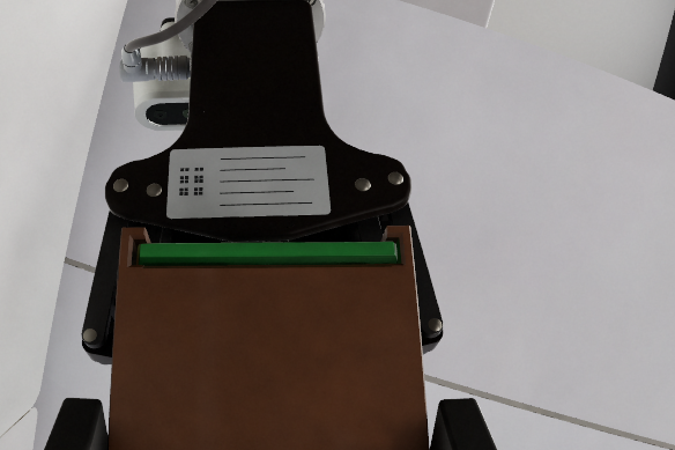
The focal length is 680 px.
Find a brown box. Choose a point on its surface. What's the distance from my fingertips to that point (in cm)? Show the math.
Where the fingertips would meet: pixel (269, 443), depth ~ 12.3 cm
Brown box: pixel (182, 382), depth ~ 12.0 cm
Forward = object depth - fingertip depth = 12.0 - 12.3 = -0.3 cm
Right of the fingertips ~ -1.6 cm
Down from the fingertips ~ -1.2 cm
Total distance = sqrt(forward**2 + right**2 + down**2) = sqrt((-0.3)**2 + (-1.6)**2 + (-1.2)**2) = 2.0 cm
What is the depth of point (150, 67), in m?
0.229
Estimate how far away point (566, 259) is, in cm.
72.2
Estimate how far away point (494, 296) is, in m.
0.743
